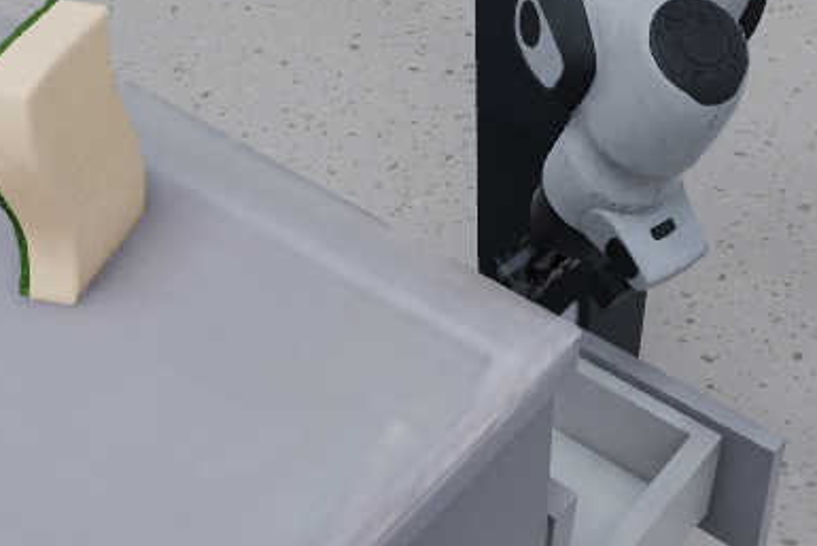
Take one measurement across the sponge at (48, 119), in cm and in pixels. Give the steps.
Real size ≈ 11.5 cm
Edge pixels: (25, 21), (87, 284)
Size in pixels = √((87 - 25)² + (284 - 21)²) = 270 px
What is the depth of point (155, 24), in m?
2.271
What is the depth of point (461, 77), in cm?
209.5
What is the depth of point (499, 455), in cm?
52.2
